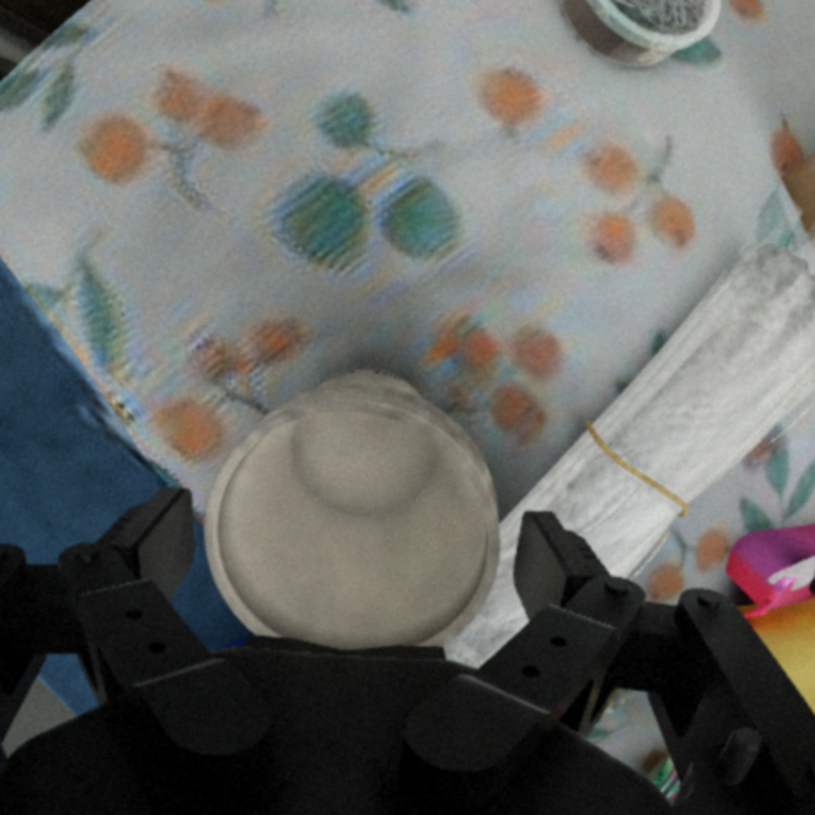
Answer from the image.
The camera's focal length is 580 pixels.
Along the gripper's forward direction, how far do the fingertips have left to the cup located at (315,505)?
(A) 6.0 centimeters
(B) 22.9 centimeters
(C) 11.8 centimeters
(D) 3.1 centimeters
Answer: A
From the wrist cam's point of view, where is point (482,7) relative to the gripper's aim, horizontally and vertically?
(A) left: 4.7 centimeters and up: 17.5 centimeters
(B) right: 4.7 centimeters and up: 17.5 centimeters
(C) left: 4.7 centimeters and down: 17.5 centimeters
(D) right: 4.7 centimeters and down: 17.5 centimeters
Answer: B
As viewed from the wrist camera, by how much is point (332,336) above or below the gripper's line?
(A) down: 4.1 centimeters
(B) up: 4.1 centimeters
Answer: B
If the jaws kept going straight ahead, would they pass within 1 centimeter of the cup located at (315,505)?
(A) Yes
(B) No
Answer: B
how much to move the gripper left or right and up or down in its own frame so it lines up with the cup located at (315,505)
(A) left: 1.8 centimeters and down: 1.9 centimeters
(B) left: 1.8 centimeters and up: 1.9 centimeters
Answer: A
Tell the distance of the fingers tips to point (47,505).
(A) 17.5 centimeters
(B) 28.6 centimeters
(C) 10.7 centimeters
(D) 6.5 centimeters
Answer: A
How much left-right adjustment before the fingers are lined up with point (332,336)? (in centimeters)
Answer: left: 1.1 centimeters
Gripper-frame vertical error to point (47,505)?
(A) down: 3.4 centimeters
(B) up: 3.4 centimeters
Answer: A
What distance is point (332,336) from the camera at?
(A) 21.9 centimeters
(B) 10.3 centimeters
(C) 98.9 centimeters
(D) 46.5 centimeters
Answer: A
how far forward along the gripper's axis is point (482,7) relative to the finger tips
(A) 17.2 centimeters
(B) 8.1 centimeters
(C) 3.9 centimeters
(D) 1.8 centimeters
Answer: B
